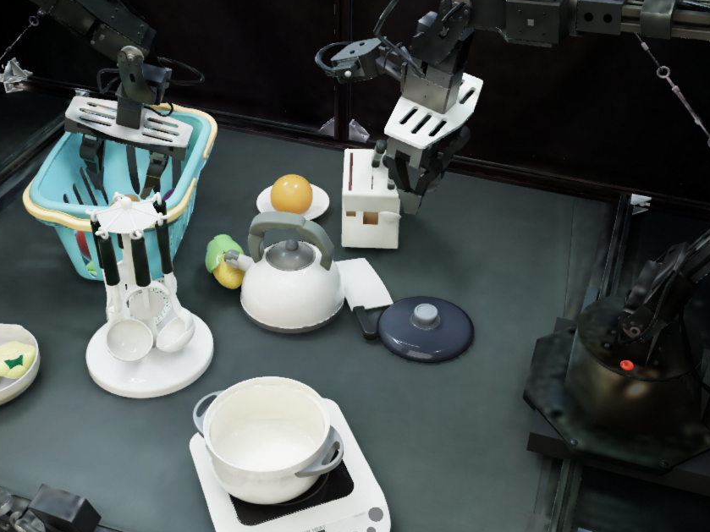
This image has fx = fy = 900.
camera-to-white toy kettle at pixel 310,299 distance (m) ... 1.044
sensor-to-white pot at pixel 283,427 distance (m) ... 0.895
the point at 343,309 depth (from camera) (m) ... 1.096
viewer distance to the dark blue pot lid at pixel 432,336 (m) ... 1.041
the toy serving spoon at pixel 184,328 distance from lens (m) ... 1.013
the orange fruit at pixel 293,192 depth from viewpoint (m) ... 1.204
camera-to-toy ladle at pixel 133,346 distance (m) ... 0.988
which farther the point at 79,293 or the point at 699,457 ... point at 79,293
